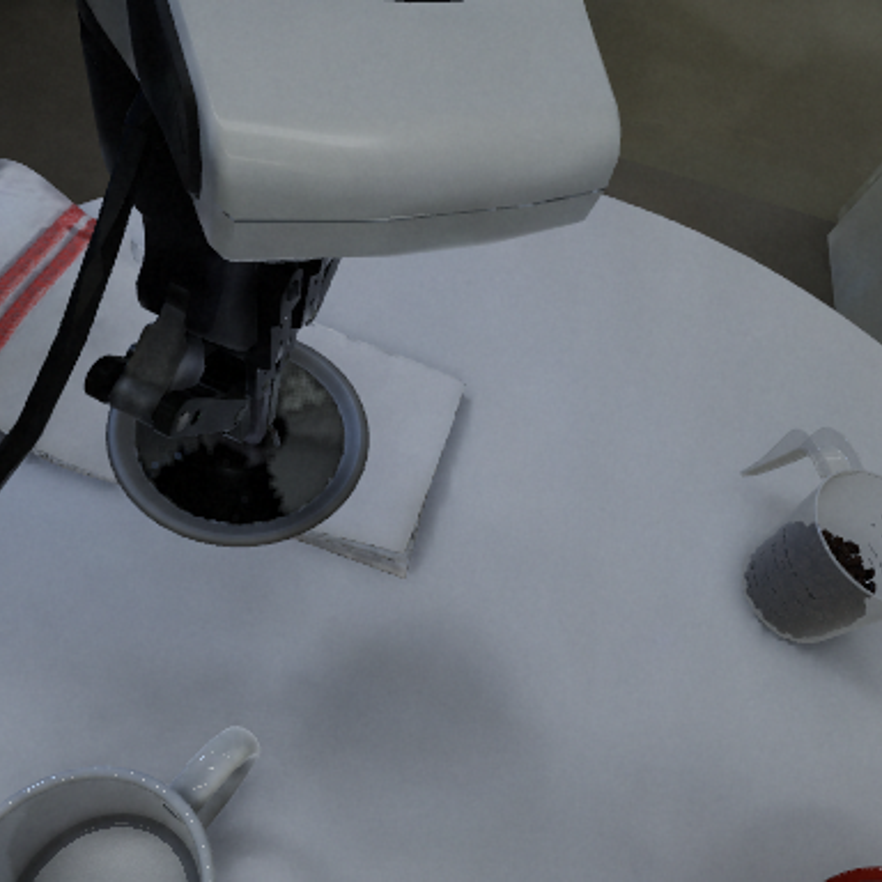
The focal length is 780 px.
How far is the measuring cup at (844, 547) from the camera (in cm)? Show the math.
Physical span ≈ 11.3 cm
Endpoints: (842, 434), (846, 631)
Apparent span = √((846 - 842)² + (631 - 434)²) = 197 px
Distance = focal length · physical span / apparent span = 780 · 11.3 / 197 = 44.7 cm
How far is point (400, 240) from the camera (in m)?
0.112
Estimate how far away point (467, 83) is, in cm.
10.8
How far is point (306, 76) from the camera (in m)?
0.100
